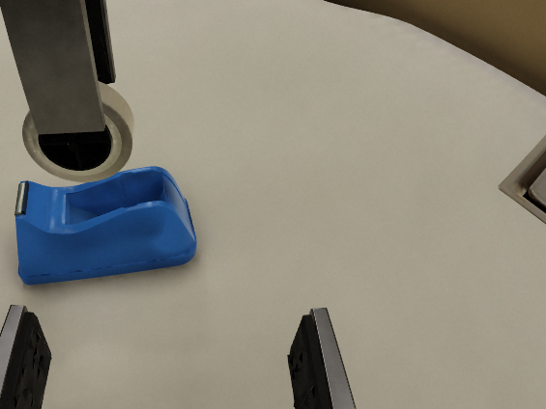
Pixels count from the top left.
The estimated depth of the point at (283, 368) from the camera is 22.4 cm.
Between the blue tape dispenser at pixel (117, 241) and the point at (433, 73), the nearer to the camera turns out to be the blue tape dispenser at pixel (117, 241).
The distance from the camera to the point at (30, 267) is 23.0 cm.
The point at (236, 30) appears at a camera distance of 48.2 cm.
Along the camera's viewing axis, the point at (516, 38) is 45.0 cm out.
